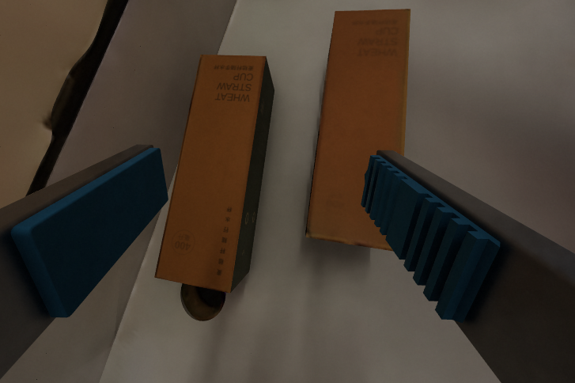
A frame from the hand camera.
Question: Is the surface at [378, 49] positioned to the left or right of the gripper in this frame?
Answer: right

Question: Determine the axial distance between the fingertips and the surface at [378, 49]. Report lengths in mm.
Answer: around 143 mm

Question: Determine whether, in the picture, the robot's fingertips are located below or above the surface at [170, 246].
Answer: above

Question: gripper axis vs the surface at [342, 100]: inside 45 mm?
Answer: no

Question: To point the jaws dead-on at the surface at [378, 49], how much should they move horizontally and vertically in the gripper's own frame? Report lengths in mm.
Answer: 95 mm right and 58 mm up

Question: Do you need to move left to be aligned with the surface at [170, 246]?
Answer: yes

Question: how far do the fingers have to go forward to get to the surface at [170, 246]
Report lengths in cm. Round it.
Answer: around 7 cm

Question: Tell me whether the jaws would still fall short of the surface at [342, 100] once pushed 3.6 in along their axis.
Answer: yes

